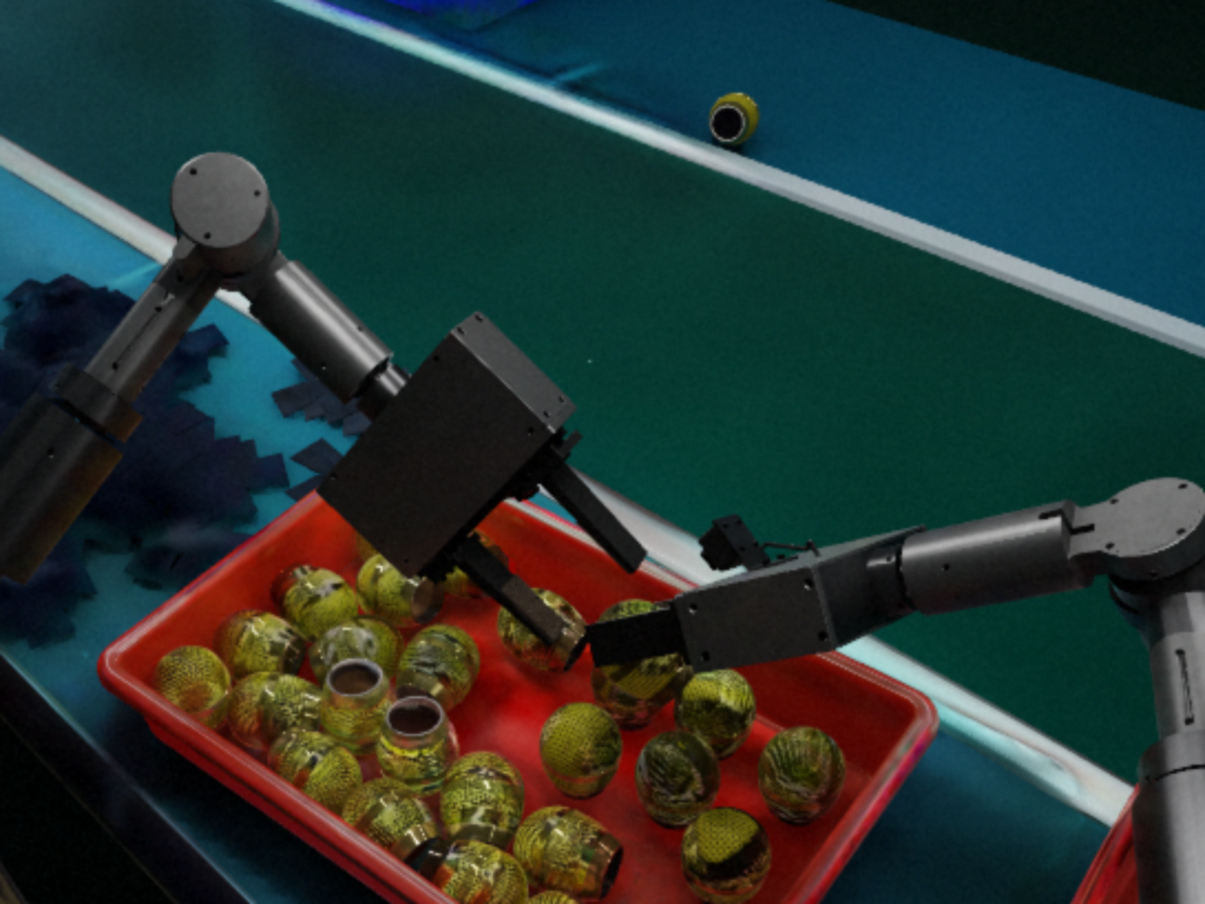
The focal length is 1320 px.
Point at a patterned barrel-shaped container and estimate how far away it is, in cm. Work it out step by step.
Pixel: (551, 847)
Edges: (515, 839), (621, 866)
Size in pixels = √((621 − 515)² + (866 − 839)²) = 109 px
Physical size ≈ 7.1 cm
Distance = focal length × physical size / size in pixels = 1320 × 7.1 / 109 = 86.0 cm
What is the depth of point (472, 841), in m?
0.812
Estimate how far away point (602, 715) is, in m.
0.856
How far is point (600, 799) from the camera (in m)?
0.882
